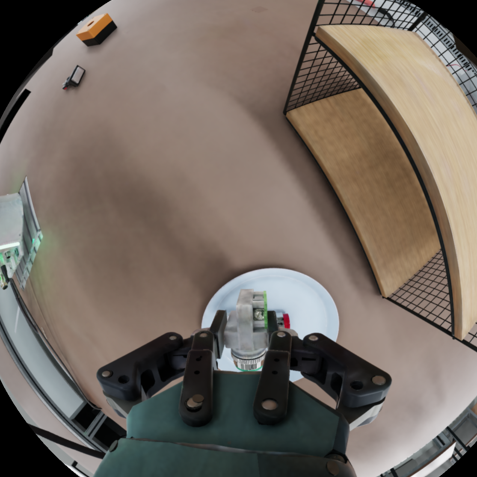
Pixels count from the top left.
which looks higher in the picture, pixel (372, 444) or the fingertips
the fingertips
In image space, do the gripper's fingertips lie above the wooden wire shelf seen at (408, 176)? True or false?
false
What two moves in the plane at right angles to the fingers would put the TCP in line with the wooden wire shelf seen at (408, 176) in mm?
right: 230; up: 157
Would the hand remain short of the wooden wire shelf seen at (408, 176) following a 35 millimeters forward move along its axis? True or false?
true
